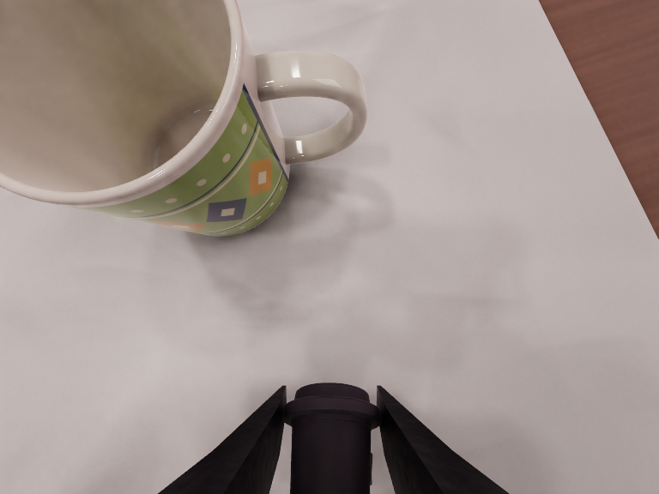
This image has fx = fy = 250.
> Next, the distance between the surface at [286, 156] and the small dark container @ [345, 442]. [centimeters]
12.0 centimeters
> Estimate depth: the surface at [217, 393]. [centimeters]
13.1 centimeters
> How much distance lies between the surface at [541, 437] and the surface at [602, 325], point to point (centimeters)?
6.7 centimeters
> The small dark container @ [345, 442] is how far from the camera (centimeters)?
7.9 centimeters
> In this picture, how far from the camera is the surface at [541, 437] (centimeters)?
12.7 centimeters
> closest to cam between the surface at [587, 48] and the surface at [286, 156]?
the surface at [286, 156]
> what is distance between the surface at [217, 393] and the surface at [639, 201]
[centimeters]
25.6 centimeters
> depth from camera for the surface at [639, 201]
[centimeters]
14.0 centimeters
